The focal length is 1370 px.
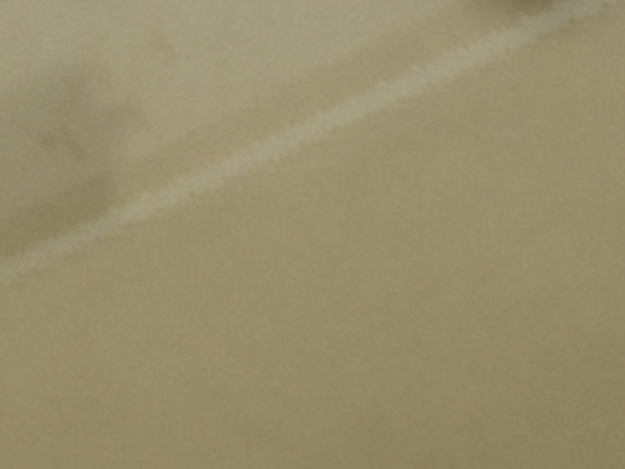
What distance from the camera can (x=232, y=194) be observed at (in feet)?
1.111

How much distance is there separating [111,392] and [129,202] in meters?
0.062

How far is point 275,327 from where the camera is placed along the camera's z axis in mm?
359

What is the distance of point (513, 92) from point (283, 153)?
0.056 m

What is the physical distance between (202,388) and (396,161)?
0.088 m

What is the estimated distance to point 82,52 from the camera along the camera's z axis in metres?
0.320

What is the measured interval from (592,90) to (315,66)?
6.4 cm

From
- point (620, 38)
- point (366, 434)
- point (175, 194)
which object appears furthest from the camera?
point (366, 434)

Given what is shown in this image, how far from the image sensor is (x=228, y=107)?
32.6 centimetres

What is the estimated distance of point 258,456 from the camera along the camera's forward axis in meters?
0.384

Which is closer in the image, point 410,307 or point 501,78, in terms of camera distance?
point 501,78

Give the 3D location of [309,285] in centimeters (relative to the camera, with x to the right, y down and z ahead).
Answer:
(-0.1, 1.3, 35.2)

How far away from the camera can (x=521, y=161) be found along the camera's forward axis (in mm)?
329

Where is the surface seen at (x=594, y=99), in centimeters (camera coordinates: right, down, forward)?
(6.5, -3.1, 31.9)

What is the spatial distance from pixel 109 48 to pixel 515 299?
0.392 ft

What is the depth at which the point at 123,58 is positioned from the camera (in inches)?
12.62

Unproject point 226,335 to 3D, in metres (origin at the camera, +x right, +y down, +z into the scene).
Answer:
(-0.023, 0.027, 0.362)

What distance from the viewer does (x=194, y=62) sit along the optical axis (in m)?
0.320

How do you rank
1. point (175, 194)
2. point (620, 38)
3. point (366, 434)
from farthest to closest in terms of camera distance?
point (366, 434) → point (175, 194) → point (620, 38)

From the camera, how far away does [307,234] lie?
34.3cm

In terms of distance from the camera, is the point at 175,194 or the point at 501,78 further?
the point at 175,194

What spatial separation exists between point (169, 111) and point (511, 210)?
86mm

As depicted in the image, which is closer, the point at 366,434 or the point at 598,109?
the point at 598,109
